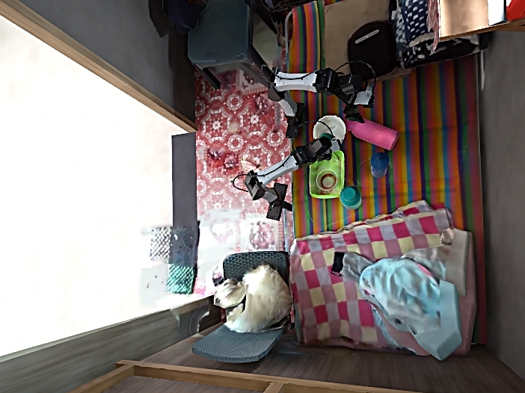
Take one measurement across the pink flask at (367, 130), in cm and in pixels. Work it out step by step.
True span ≈ 26.8 cm
Opposite edges: (346, 122), (396, 141)
Span in pixels = √((396 − 346)² + (141 − 122)²) = 53 px
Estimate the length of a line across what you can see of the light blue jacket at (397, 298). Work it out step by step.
True span ≈ 27.9 cm
Opposite edges: (384, 316), (421, 266)
Span in pixels = √((421 − 384)² + (316 − 266)²) = 62 px
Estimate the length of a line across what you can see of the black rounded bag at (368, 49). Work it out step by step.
True span ≈ 22.4 cm
Opposite edges: (347, 51), (393, 47)
Span in pixels = √((393 − 347)² + (51 − 47)²) = 46 px
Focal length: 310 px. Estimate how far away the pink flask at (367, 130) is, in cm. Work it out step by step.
Depth = focal length × true span ÷ span in pixels = 310 × 26.8 ÷ 53 = 156.8 cm
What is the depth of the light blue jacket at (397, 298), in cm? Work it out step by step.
Depth = focal length × true span ÷ span in pixels = 310 × 27.9 ÷ 62 = 139.5 cm
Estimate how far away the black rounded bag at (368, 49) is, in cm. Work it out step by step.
Depth = focal length × true span ÷ span in pixels = 310 × 22.4 ÷ 46 = 151.0 cm
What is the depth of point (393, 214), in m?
1.59
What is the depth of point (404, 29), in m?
1.47
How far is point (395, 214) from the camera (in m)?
1.59
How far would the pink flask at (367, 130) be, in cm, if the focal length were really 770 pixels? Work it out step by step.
Depth = focal length × true span ÷ span in pixels = 770 × 26.8 ÷ 53 = 389.4 cm
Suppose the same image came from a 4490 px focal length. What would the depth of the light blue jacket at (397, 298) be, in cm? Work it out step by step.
Depth = focal length × true span ÷ span in pixels = 4490 × 27.9 ÷ 62 = 2020.5 cm
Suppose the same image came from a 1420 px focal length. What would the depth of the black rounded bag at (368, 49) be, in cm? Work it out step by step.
Depth = focal length × true span ÷ span in pixels = 1420 × 22.4 ÷ 46 = 691.5 cm
